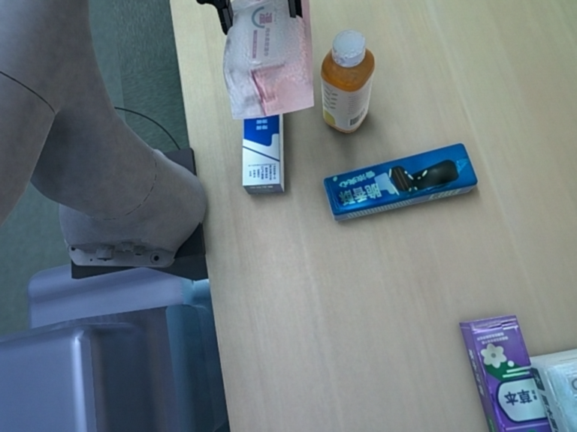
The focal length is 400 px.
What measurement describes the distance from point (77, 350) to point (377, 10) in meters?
0.697

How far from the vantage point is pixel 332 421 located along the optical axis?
521mm

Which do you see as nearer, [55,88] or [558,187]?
[55,88]

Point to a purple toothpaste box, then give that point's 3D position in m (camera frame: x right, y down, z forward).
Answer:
[512, 406], at (0.260, 0.222, 0.465)

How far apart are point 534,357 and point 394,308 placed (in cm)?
17.9

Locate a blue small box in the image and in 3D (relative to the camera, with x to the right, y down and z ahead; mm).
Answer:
[453,174], at (224, -57, 544)

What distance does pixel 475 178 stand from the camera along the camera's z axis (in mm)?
540

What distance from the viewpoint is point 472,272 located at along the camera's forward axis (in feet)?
1.797

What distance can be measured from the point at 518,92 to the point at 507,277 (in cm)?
28.1

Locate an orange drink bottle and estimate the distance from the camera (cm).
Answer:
(345, 105), 53.5 cm

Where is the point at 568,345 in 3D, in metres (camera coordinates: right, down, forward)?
(0.358, 0.166, 0.512)

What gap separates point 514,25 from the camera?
634mm

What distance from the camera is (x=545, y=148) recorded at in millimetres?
579

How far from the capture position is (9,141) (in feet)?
0.892

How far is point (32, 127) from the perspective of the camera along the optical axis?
11.35 inches

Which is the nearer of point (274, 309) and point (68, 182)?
point (68, 182)

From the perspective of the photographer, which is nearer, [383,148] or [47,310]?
[383,148]

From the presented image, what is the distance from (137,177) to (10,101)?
0.172 metres

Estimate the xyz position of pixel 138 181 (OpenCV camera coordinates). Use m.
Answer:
(-0.164, -0.037, 0.440)

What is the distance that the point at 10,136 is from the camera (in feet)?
0.892
